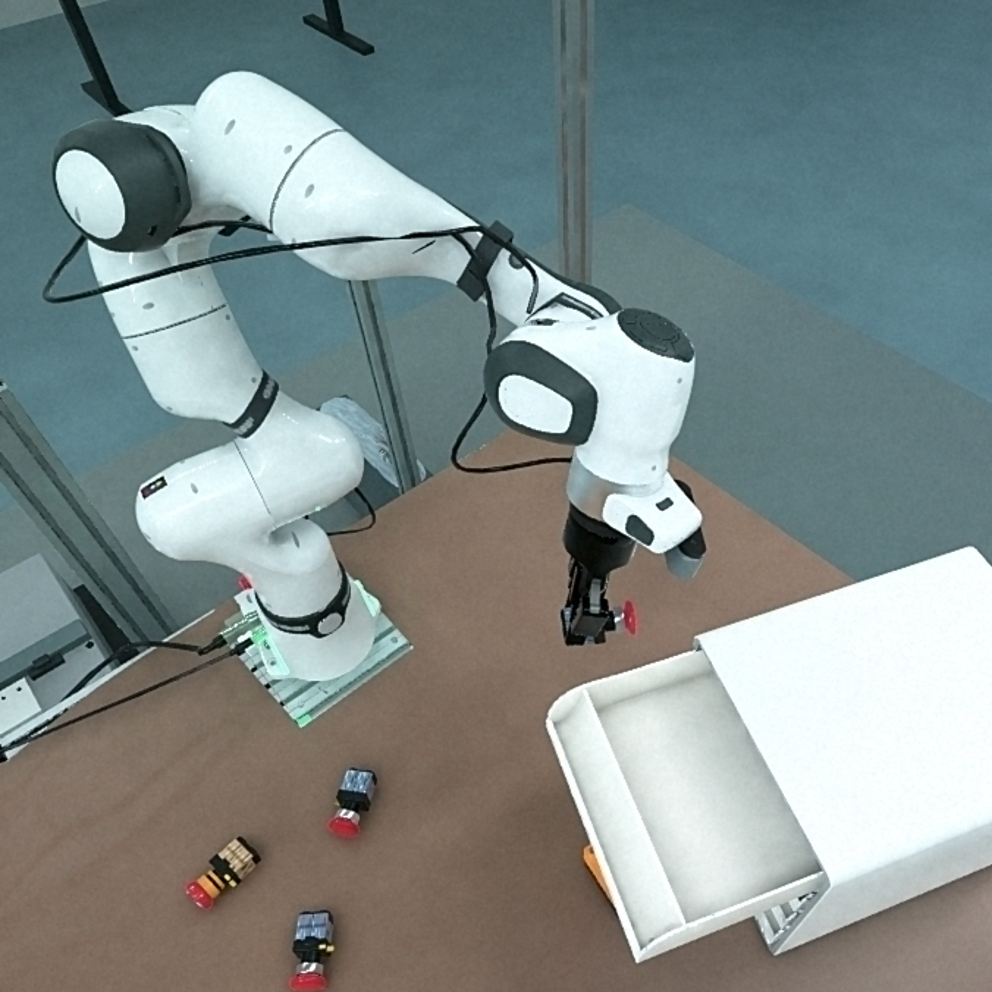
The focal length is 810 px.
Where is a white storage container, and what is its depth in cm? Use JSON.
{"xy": [909, 747], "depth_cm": 80.1}
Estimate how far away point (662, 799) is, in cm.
84.8
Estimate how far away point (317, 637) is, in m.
1.095
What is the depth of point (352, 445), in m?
0.937
